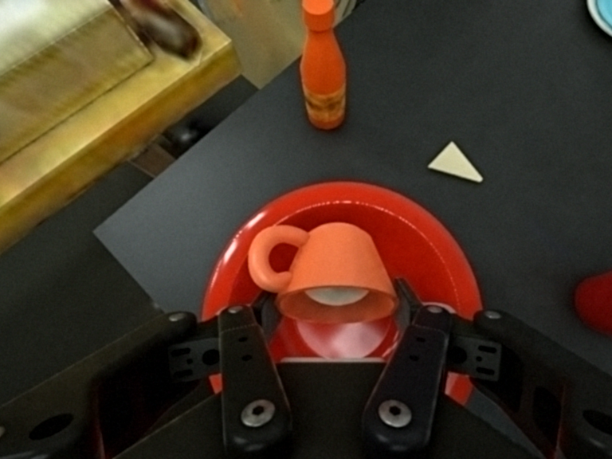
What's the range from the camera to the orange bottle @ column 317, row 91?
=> 20.8 cm.
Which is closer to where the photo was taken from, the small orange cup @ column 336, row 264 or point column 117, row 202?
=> The small orange cup @ column 336, row 264.
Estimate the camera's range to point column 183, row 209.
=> 25.6 cm.
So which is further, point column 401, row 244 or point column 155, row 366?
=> Point column 401, row 244.
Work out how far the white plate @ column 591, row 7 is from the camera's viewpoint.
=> 24.2 cm.
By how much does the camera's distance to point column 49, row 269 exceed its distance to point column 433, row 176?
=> 86.6 cm.
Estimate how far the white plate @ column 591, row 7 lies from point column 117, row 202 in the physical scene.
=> 133.2 cm.
